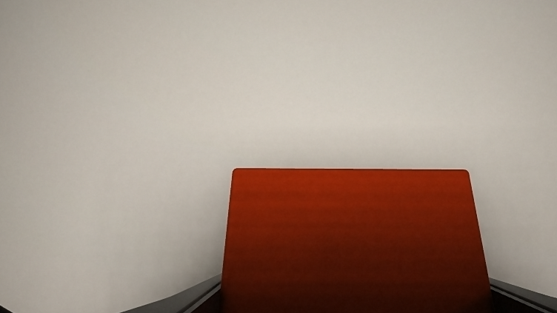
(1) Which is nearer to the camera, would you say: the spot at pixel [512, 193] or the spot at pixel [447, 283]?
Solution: spot at pixel [447, 283]
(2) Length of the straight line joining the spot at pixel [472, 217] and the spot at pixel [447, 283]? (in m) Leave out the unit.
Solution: 0.016
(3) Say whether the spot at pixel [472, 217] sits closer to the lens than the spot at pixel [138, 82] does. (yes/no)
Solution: yes
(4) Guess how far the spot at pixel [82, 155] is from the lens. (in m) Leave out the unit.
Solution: 0.199
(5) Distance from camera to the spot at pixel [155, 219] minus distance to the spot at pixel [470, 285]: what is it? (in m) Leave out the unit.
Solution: 0.082
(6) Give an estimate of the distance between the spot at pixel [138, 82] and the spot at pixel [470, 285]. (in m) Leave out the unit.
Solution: 0.151
